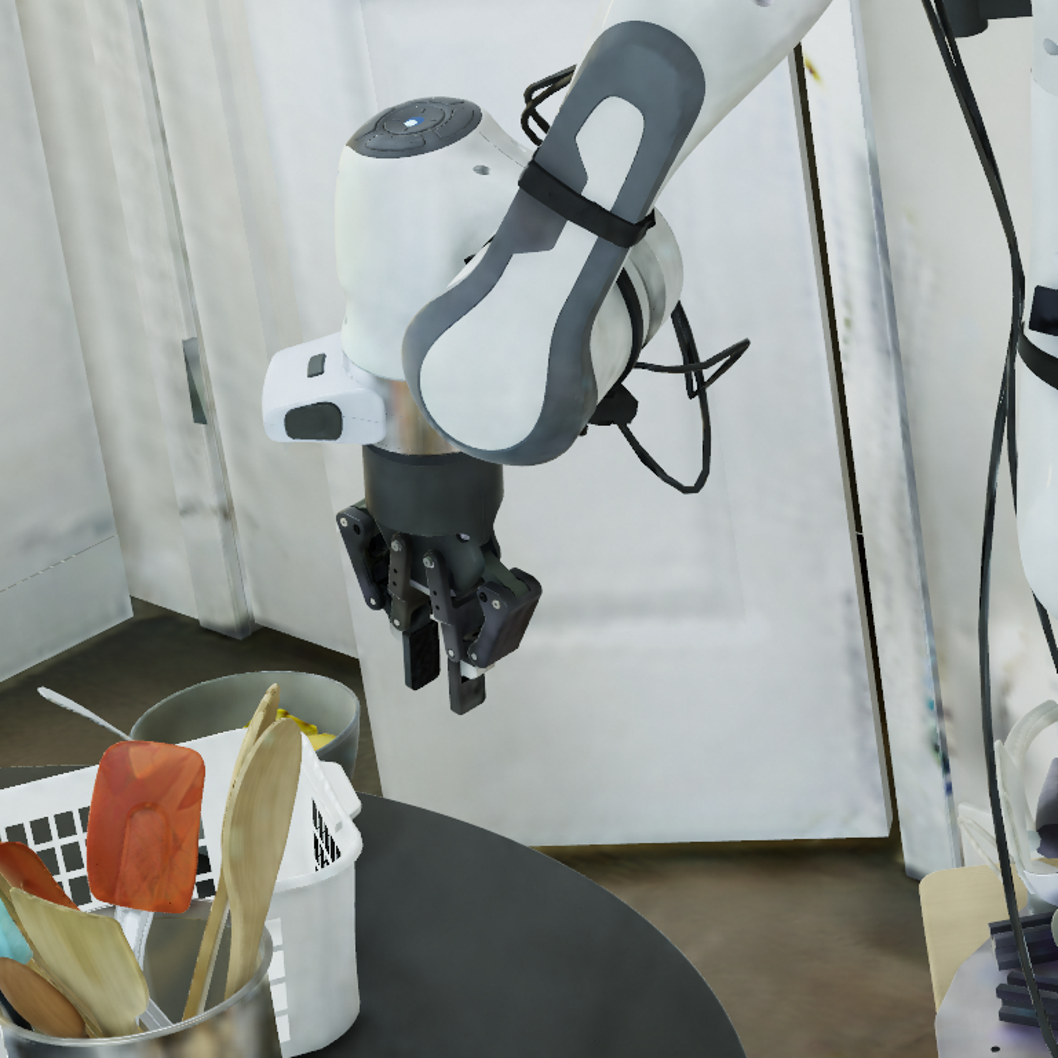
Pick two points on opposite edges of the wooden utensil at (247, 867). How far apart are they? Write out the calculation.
Physical span: about 13.1 cm
Edges: (227, 973), (277, 720)
Span in pixels = sqrt((277 - 227)^2 + (973 - 720)^2) = 258 px
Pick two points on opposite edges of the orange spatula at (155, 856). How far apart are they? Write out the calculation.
Physical span: about 5.7 cm
Edges: (86, 851), (198, 860)
Span in pixels = sqrt((198 - 86)^2 + (860 - 851)^2) = 112 px
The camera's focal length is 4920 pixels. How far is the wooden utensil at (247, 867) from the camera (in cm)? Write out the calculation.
Distance from the camera = focal length * physical span / span in pixels = 4920 * 13.1 / 258 = 249.8 cm
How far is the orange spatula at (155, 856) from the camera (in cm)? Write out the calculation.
Distance from the camera = focal length * physical span / span in pixels = 4920 * 5.7 / 112 = 250.4 cm
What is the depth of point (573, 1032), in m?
2.638
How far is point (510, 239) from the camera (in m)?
2.394
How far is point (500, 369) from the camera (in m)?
2.416
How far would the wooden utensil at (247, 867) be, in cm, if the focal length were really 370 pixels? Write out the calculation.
Distance from the camera = focal length * physical span / span in pixels = 370 * 13.1 / 258 = 18.8 cm
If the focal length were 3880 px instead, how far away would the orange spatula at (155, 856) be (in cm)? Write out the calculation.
Distance from the camera = focal length * physical span / span in pixels = 3880 * 5.7 / 112 = 197.5 cm
